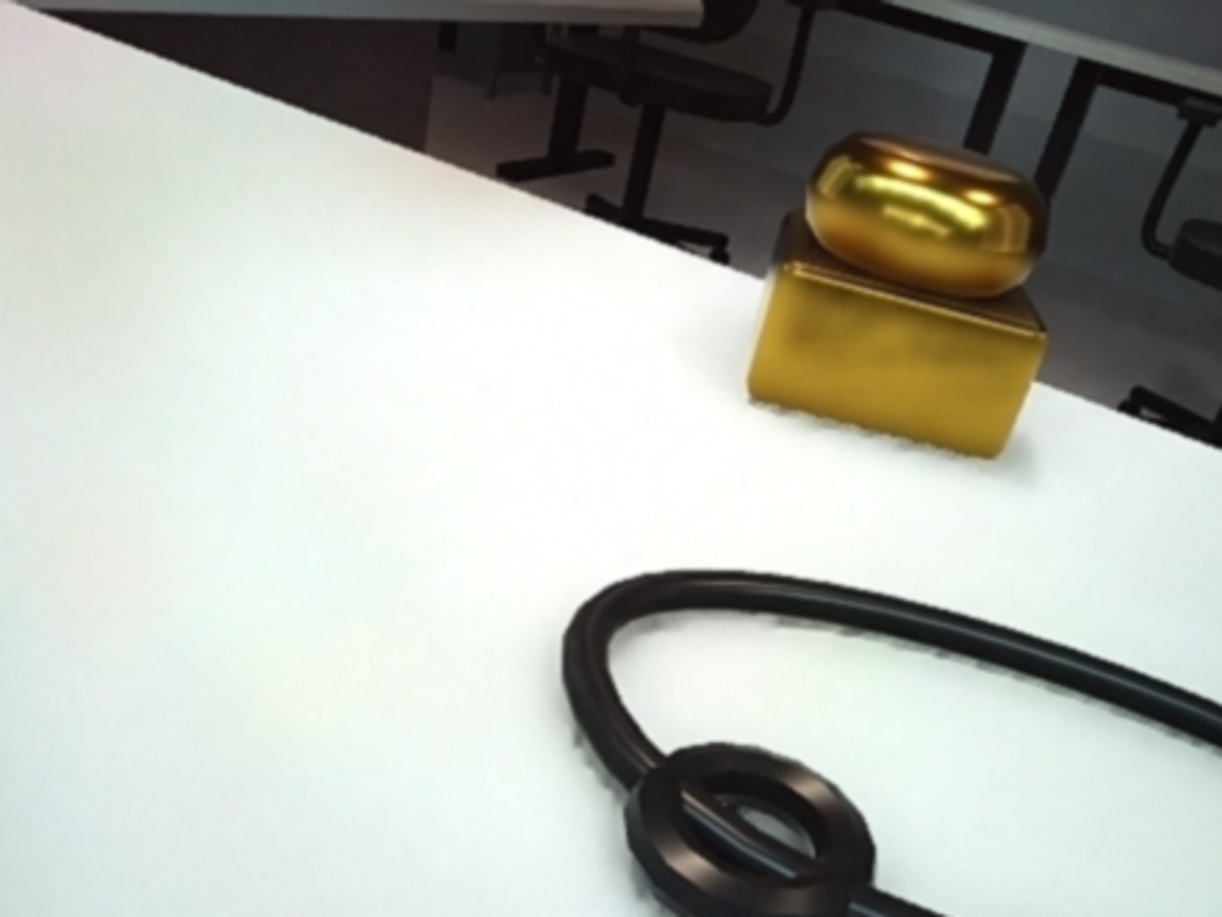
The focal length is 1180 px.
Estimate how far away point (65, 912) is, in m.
0.09
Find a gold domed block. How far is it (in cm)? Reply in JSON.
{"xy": [888, 347], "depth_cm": 21.1}
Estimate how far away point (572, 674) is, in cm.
12.7
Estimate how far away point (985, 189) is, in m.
0.20
